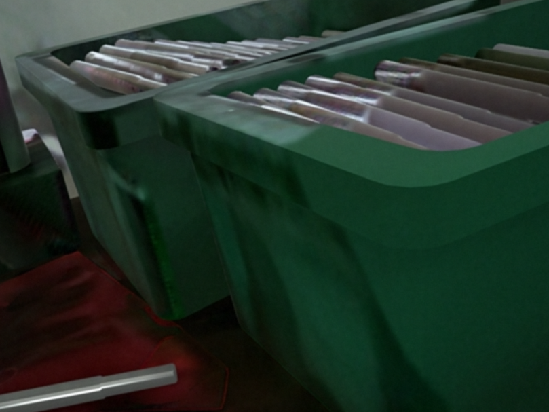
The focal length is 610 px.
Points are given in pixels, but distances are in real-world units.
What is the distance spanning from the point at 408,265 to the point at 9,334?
10.87 inches

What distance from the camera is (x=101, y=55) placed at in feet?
1.323

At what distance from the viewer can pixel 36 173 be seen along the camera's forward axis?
1.381ft

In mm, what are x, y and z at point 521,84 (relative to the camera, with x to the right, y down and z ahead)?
(106, -52, 270)

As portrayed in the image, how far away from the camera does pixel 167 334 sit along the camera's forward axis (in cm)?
34.6

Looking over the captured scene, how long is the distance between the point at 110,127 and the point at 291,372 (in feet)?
0.478

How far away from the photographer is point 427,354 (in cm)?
19.5

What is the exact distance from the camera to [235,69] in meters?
0.323

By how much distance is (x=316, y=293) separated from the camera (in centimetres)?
23.6

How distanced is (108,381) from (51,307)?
107mm

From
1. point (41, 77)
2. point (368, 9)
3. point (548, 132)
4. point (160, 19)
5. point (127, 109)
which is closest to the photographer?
point (548, 132)

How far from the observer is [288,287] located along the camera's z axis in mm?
257

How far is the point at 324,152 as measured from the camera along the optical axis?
0.187 meters

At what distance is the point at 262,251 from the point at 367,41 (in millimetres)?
146

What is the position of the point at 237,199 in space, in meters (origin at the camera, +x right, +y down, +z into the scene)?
(-0.016, -0.002, 0.266)

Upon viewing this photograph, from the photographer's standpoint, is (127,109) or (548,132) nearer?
(548,132)

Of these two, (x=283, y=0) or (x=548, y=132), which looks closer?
(x=548, y=132)

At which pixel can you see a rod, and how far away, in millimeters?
[9, 408], 286 millimeters
